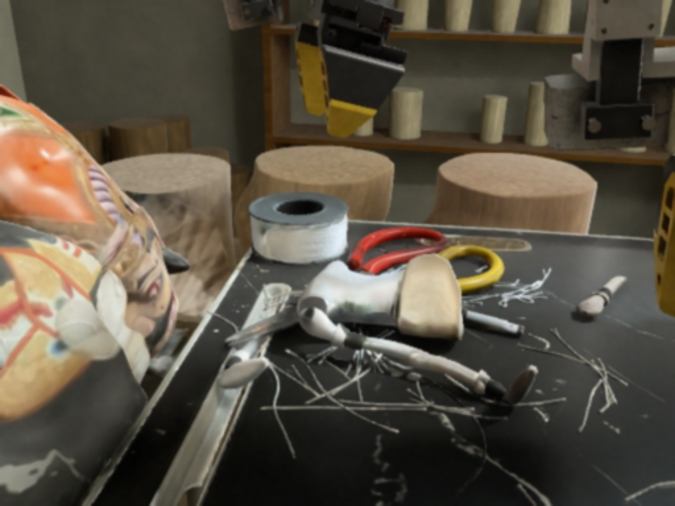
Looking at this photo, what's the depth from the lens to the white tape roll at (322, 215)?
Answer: 535 millimeters.
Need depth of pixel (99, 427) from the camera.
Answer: 306 millimeters.
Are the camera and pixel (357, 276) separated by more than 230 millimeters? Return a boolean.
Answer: True
